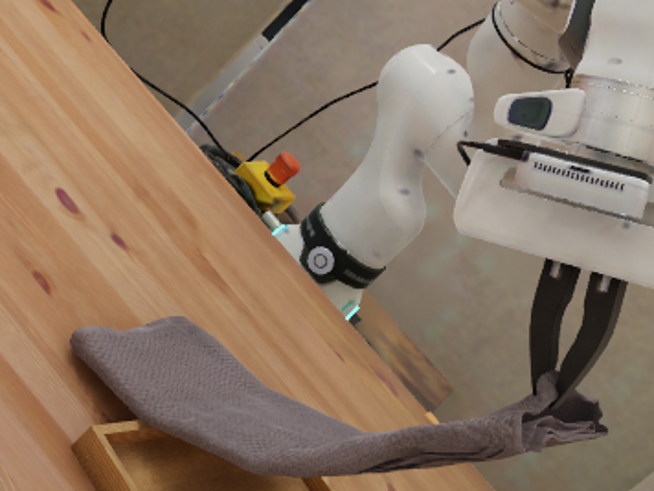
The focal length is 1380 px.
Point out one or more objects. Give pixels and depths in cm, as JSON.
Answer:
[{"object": "emergency stop button", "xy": [259, 184], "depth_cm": 190.4}, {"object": "towel", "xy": [217, 388], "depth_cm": 113.0}]

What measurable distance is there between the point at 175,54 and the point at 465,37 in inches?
18.70

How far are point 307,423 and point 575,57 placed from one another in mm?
355

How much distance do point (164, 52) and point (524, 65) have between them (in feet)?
2.80

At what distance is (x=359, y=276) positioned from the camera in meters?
1.74

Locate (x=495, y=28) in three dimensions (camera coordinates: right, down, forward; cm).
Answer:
(18.7, -24.1, 154.8)

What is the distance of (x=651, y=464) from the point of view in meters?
2.09

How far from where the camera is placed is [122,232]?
1.28m

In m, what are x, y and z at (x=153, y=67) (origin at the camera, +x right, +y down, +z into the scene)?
(-0.284, -0.292, 2.250)

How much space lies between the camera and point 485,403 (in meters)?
2.17

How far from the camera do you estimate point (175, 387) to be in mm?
1084

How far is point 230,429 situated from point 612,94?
36.7 centimetres

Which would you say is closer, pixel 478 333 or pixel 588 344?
pixel 588 344

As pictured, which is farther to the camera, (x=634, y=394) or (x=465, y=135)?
(x=634, y=394)

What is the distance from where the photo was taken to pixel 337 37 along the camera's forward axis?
218.0cm

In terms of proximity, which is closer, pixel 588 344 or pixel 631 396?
pixel 588 344

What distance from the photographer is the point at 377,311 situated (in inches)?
81.46

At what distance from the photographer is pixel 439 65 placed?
167.9 centimetres
